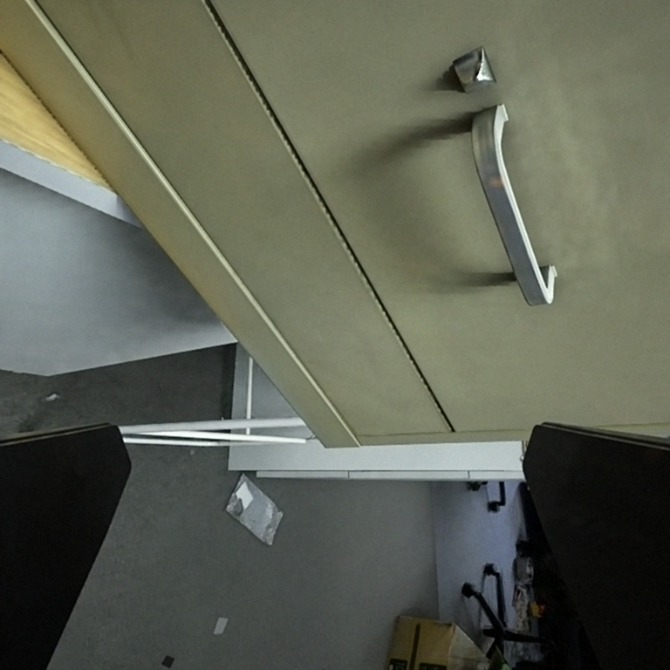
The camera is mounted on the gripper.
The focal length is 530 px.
the spot at pixel x=425, y=3 sideways distance from gripper: Right 3.6 cm
the spot at pixel x=632, y=206 sideways distance from gripper: Right 13.1 cm
the spot at pixel x=281, y=154 sideways distance from gripper: Left 2.6 cm
the spot at pixel x=281, y=154 axial distance ahead of gripper: 20.5 cm
lens-to-spot at pixel x=425, y=3 distance: 20.2 cm
remaining fingertip advance to the spot at pixel x=632, y=206: 15.5 cm
